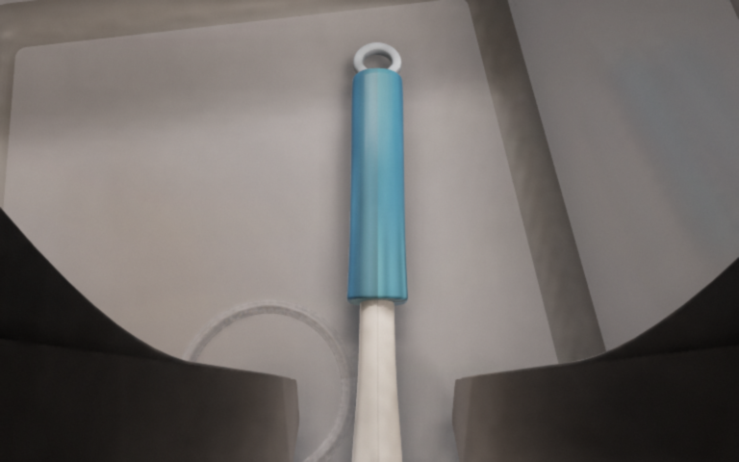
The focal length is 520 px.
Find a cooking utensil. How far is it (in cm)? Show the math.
Location: (385, 217)
Endpoints: (348, 252), (405, 252)
Apparent size = 405 - 348 = 57 px
Real size ≈ 1.3 cm
Depth = focal length × real size / apparent size = 520 × 1.3 / 57 = 11.9 cm
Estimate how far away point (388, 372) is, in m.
0.109
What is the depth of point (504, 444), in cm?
7.3
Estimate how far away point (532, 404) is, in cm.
6.2
